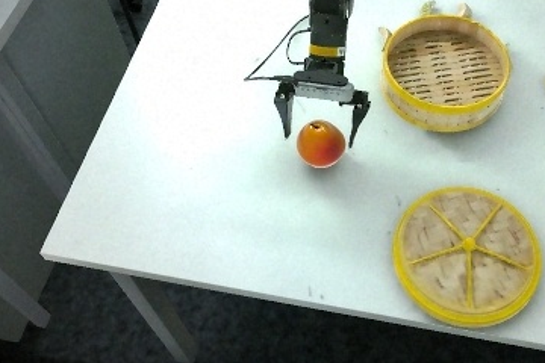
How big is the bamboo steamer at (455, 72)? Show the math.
Real span: about 21.9 cm
Edges: (381, 72), (510, 72)
Span in pixels = 510 - 381 = 129 px
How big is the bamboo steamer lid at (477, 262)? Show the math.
Real span: about 21.8 cm
Edges: (398, 223), (534, 291)
Span in pixels = sqrt((534 - 398)^2 + (291 - 223)^2) = 152 px
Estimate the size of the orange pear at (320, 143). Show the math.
Real span: about 7.7 cm
Edges: (303, 127), (337, 160)
Span in pixels = sqrt((337 - 303)^2 + (160 - 127)^2) = 47 px
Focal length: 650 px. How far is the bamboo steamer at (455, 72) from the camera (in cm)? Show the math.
Depth = focal length * real span / span in pixels = 650 * 21.9 / 129 = 110.3 cm
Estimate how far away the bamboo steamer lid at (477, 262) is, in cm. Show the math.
Depth = focal length * real span / span in pixels = 650 * 21.8 / 152 = 93.2 cm
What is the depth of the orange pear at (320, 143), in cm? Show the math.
Depth = focal length * real span / span in pixels = 650 * 7.7 / 47 = 106.5 cm
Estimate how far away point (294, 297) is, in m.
0.95
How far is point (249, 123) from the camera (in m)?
1.14
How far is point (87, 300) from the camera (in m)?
1.73
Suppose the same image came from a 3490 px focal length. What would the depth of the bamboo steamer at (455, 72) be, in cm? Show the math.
Depth = focal length * real span / span in pixels = 3490 * 21.9 / 129 = 592.5 cm
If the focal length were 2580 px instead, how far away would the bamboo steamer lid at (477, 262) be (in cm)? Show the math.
Depth = focal length * real span / span in pixels = 2580 * 21.8 / 152 = 370.0 cm
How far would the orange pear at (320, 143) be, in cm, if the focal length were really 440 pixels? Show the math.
Depth = focal length * real span / span in pixels = 440 * 7.7 / 47 = 72.1 cm
